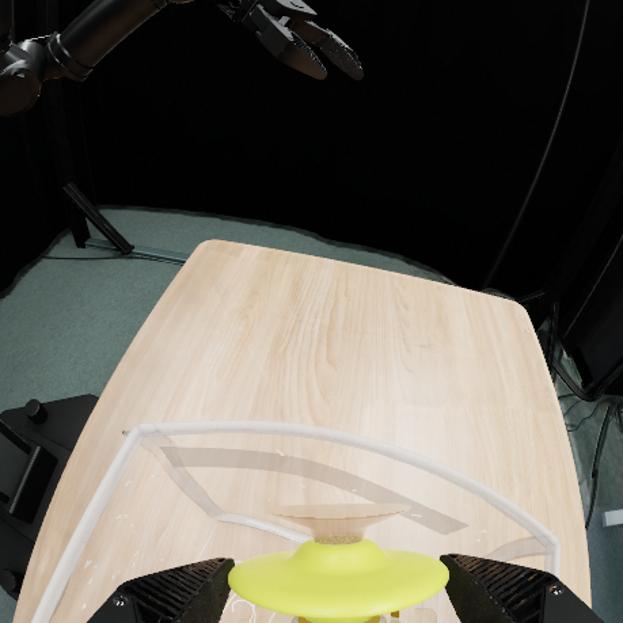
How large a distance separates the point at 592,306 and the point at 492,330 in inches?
51.92

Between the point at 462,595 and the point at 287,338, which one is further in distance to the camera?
the point at 287,338

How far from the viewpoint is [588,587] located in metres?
0.193

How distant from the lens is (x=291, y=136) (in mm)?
1493

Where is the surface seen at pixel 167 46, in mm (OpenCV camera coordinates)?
(-738, -1332, 1214)

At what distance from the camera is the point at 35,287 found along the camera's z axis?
135.5 centimetres

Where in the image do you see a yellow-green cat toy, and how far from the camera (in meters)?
(346, 595), 0.074 meters

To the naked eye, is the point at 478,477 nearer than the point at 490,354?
Yes

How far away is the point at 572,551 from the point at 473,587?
13.52 inches

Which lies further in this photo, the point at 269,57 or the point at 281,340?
the point at 269,57

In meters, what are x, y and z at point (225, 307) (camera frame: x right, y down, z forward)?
(-0.118, -0.006, 0.455)

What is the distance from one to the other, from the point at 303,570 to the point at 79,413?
0.844 metres

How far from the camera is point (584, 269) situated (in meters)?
1.312

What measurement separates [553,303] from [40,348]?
2273 millimetres

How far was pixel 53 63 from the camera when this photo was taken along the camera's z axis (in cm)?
24.5

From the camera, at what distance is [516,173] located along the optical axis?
45.95 inches

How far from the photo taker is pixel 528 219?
1.351m

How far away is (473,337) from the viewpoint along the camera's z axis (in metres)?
0.467
